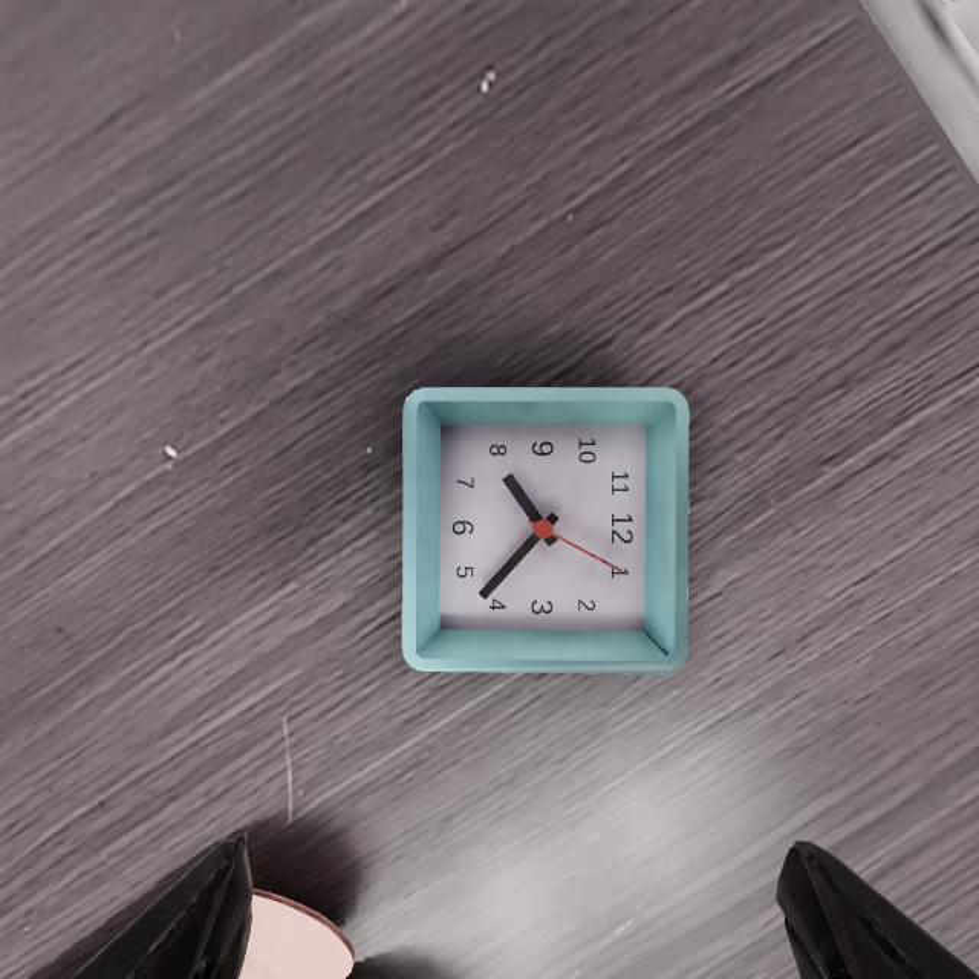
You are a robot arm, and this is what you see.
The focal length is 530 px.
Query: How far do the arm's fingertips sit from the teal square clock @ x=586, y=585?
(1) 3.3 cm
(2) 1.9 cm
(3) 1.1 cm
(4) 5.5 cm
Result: (4) 5.5 cm
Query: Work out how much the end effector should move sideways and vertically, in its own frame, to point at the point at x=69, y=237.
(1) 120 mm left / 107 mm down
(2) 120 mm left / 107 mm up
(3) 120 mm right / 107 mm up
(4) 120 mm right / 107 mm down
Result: (2) 120 mm left / 107 mm up
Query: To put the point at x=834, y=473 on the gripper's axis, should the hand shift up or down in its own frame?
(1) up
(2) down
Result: (1) up
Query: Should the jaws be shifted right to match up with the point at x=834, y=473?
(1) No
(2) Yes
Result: (2) Yes
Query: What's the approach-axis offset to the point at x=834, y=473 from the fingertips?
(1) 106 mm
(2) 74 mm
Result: (2) 74 mm
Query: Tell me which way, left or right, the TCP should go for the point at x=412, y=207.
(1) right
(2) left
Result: (2) left
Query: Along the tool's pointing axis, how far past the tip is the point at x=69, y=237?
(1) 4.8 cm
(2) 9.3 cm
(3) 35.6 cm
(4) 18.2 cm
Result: (2) 9.3 cm
